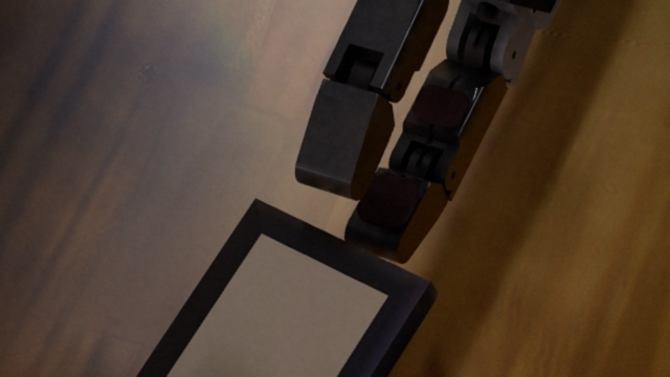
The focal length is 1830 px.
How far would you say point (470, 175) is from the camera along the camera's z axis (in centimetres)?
113.0

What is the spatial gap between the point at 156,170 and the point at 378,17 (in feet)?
0.871

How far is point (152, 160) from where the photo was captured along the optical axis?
1136mm

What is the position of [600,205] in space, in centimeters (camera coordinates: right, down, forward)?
(16.3, 1.1, 112.3)

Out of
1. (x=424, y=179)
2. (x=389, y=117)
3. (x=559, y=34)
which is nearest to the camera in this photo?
(x=389, y=117)

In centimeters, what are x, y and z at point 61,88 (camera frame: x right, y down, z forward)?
(-17.2, -6.3, 115.3)

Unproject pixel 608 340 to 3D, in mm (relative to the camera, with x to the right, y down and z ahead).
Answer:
(164, 91, 1094)

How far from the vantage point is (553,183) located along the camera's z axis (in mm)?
1128

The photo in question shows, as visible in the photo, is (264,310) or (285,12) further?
(285,12)

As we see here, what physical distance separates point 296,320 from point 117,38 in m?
0.320

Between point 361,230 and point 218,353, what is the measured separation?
0.108 meters

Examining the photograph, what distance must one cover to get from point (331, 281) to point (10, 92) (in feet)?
1.070

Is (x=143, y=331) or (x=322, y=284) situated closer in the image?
(x=322, y=284)

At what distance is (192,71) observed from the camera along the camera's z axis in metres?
1.156

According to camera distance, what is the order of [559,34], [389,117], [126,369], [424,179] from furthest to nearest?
[559,34], [126,369], [424,179], [389,117]

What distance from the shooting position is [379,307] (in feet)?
2.960

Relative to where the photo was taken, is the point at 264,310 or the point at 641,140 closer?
the point at 264,310

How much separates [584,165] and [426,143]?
0.548 feet

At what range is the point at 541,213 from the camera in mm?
1122

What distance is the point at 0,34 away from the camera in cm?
116.6

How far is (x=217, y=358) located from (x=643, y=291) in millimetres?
306

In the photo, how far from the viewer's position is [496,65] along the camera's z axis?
1.015 metres

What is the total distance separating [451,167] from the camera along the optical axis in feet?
3.254
